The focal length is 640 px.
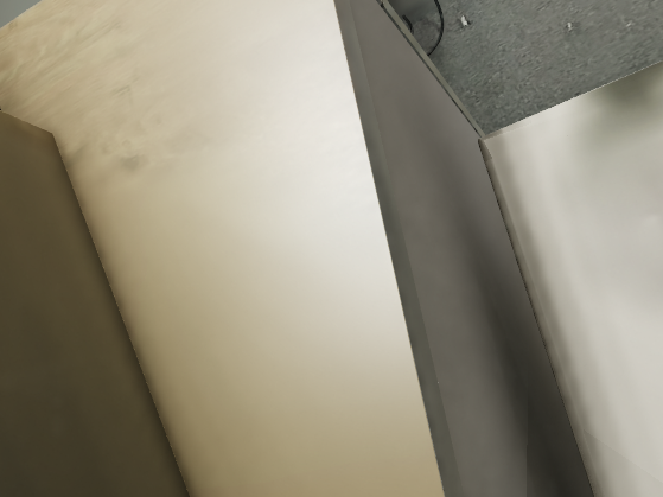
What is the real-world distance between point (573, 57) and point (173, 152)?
1.03m

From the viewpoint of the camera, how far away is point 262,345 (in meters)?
0.38

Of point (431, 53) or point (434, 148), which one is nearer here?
point (434, 148)

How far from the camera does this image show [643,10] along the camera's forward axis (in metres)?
1.20

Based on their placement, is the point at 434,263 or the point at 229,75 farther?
the point at 434,263

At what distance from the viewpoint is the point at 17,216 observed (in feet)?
1.36

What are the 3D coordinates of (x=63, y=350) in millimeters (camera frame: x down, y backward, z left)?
(58, -371, 153)

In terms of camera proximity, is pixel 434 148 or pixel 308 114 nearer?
pixel 308 114

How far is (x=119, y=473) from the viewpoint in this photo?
34.4cm

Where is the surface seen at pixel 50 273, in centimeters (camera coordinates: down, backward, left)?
(1.6, -40.5, 17.5)

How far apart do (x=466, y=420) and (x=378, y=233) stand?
0.508 ft

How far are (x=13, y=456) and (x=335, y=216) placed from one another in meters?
0.20

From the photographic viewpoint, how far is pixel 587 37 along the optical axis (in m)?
1.24

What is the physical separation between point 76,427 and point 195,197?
0.530 ft

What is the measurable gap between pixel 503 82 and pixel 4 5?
6.054 ft

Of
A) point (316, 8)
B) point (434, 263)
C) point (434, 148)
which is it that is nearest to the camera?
point (316, 8)

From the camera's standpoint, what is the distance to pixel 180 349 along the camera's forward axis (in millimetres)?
406

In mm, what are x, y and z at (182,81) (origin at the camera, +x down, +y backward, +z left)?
(-118, -459, 105)

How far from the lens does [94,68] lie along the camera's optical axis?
20.10 inches

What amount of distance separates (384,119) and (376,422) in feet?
0.78

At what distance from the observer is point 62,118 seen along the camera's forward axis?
516mm

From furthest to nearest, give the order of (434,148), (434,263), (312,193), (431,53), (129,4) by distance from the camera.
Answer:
(431,53) → (434,148) → (129,4) → (434,263) → (312,193)

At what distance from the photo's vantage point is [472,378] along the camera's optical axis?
467 millimetres
